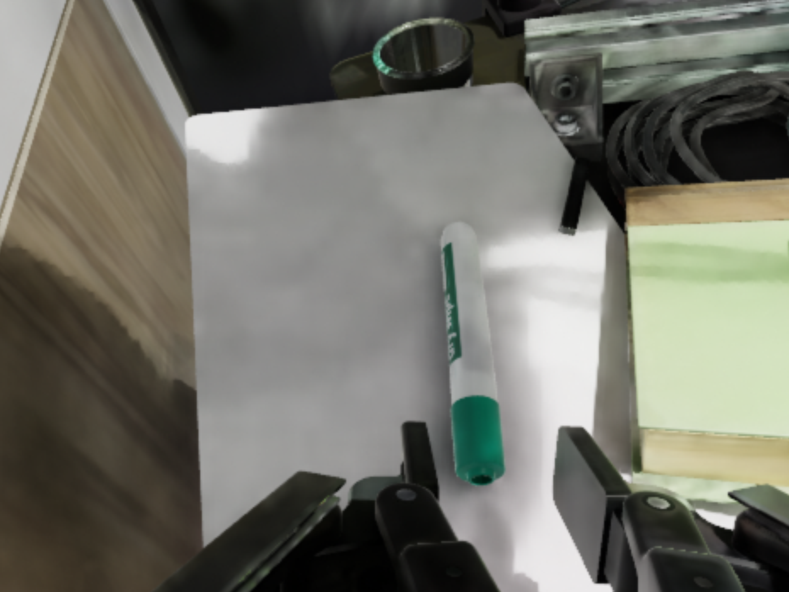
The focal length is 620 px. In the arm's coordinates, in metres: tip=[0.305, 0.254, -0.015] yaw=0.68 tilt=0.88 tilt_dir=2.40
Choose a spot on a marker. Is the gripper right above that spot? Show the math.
Marker: pixel (482, 382)
Where the gripper would land: (495, 514)
Gap right in the image ≈ -0.001 m
Gap up in the image ≈ 0.040 m
Image right, in the arm's axes = (cos(yaw), sin(yaw)) = (cos(0.68), sin(0.68)) = (0.778, 0.629)
Image up, in the arm's axes = (-sin(yaw), cos(yaw)) = (-0.629, 0.778)
Move = gap right · image right + gap up · image up = -0.001 · (0.778, 0.629) + 0.040 · (-0.629, 0.778) = (-0.026, 0.030) m
Target = tip + move = (0.305, 0.254) + (-0.026, 0.030) = (0.279, 0.284) m
Length of the move = √((-0.026)² + 0.030²) = 0.040 m
Lined up (within 0.02 m)? 0.040 ≥ 0.02, so no
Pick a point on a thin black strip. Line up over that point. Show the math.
Thin black strip: pixel (572, 212)
Where the gripper would land: (495, 514)
Gap right in the image ≈ 0.047 m
Gap up in the image ≈ 0.146 m
Image right, in the arm's axes = (cos(yaw), sin(yaw)) = (cos(0.68), sin(0.68)) = (0.778, 0.629)
Image up, in the arm's axes = (-sin(yaw), cos(yaw)) = (-0.629, 0.778)
Move = gap right · image right + gap up · image up = 0.047 · (0.778, 0.629) + 0.146 · (-0.629, 0.778) = (-0.055, 0.143) m
Target = tip + move = (0.305, 0.254) + (-0.055, 0.143) = (0.250, 0.397) m
Length of the move = √((-0.055)² + 0.143²) = 0.153 m
Lined up to begin with (within 0.02 m)? 0.153 ≥ 0.02, so no
